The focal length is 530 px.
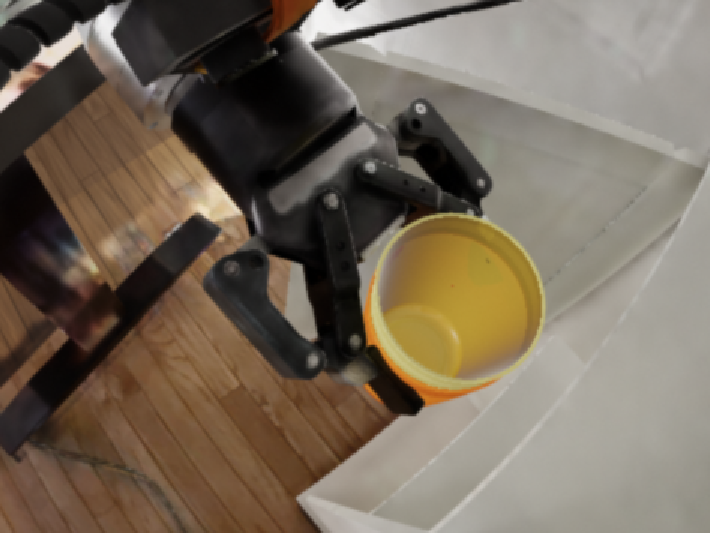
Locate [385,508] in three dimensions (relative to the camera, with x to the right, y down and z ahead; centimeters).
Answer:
(4.6, 27.2, 56.8)

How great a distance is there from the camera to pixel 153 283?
0.989 m

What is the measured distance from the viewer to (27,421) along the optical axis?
847mm

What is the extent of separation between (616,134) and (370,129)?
21.9 cm

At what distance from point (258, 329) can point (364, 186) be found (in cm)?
7.9

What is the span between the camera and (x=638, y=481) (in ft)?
0.809

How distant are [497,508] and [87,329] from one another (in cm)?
81.2

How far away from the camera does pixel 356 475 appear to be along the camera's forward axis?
93.9 centimetres

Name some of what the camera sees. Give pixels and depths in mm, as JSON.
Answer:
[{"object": "yellow cup", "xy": [457, 281], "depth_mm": 273}]

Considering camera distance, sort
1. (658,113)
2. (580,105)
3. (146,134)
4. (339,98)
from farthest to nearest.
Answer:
1. (146,134)
2. (580,105)
3. (658,113)
4. (339,98)

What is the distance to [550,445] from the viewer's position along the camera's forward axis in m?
0.249

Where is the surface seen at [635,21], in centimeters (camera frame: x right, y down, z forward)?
(33.3, -24.6, 50.5)

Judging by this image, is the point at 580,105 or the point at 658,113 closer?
the point at 658,113

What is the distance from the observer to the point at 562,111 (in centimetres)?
35.2

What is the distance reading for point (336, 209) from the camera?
219mm

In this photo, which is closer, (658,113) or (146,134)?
(658,113)

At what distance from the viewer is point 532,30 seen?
0.606m

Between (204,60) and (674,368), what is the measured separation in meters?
0.294
